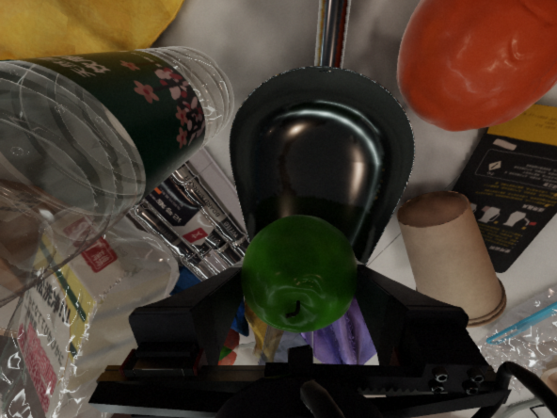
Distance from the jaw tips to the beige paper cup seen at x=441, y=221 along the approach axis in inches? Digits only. 0.5
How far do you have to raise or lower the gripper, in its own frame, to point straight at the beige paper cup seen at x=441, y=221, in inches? up 1.2
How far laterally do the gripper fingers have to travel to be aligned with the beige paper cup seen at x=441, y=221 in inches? right 4.3
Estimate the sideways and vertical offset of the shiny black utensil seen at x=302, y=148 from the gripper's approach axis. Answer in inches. right 0.1, up 3.1
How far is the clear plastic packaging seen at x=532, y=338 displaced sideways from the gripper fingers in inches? right 10.3
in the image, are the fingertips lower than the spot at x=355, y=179 yes
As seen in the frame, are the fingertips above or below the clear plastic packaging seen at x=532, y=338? above
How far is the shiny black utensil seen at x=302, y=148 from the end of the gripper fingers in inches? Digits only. 3.7
